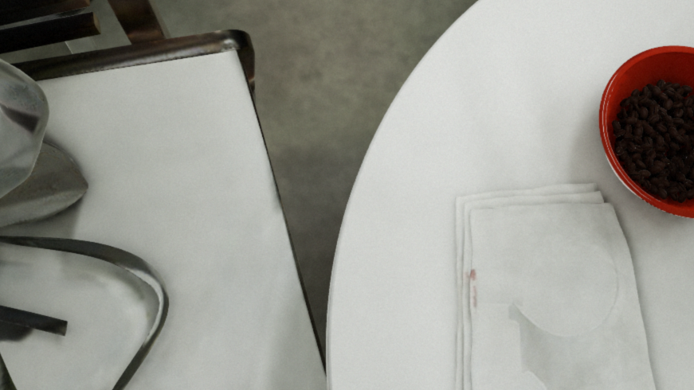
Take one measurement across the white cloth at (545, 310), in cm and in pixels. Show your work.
True size ≈ 16.4 cm
Edge pixels: (457, 328), (637, 293)
Size in the image = sqrt((637 - 457)^2 + (328 - 293)^2) = 183 px
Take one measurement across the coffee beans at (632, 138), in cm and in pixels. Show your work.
True size ≈ 3.2 cm
Edge pixels: (630, 117), (634, 151)
Size in the image = sqrt((634 - 630)^2 + (151 - 117)^2) = 34 px
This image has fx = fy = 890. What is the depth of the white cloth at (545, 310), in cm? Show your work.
Distance = focal length * true size / size in the image = 890 * 16.4 / 183 = 79.8 cm
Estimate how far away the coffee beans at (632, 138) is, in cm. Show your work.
Distance = focal length * true size / size in the image = 890 * 3.2 / 34 = 83.8 cm
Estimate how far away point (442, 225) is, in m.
0.806
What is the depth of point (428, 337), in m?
0.775
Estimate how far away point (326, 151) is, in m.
1.597
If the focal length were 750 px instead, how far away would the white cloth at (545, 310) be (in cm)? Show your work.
Distance = focal length * true size / size in the image = 750 * 16.4 / 183 = 67.2 cm
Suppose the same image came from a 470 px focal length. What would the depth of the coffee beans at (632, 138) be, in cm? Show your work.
Distance = focal length * true size / size in the image = 470 * 3.2 / 34 = 44.2 cm
